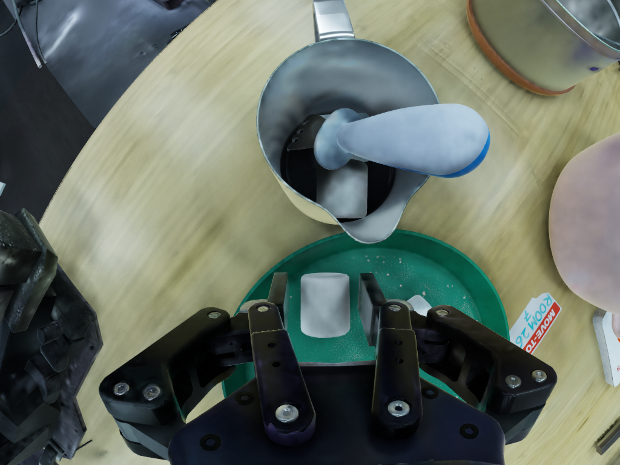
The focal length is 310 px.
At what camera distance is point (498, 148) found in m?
0.183

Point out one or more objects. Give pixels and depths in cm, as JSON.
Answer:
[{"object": "marshmallow", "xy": [318, 310], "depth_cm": 15.5}, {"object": "utensil", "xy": [447, 140], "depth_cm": 7.5}]

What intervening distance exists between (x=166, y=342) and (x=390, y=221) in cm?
8.9

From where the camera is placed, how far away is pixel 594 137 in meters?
0.179

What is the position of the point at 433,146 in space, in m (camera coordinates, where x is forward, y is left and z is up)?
(0.078, -0.034, 0.024)

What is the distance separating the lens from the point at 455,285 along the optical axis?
179 mm

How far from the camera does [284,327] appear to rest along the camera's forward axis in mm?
128

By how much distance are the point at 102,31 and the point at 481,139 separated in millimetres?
379

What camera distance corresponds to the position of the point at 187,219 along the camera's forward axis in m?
0.189

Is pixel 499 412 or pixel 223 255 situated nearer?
pixel 499 412

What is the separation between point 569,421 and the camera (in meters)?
0.181

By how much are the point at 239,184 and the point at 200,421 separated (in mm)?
148

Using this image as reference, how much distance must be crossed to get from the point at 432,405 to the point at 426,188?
14.4 cm

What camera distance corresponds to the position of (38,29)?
9.30 inches

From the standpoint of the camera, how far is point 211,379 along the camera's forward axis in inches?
4.07

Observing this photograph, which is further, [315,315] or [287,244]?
[287,244]

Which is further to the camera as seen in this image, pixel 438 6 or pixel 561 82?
pixel 438 6

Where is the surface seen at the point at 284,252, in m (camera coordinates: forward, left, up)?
(0.187, 0.016, -0.012)
